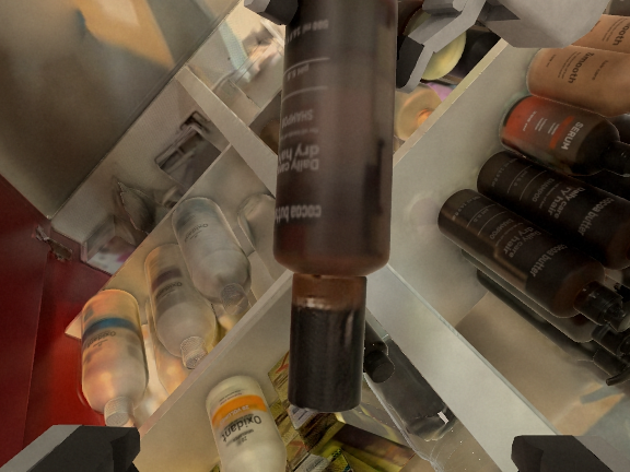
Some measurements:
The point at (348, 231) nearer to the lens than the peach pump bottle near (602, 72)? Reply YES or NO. YES
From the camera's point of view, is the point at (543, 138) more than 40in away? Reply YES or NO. NO
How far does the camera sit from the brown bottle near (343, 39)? approximately 5.9in
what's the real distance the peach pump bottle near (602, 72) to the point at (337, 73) approximately 15.1in
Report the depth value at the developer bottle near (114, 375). approximately 25.3in
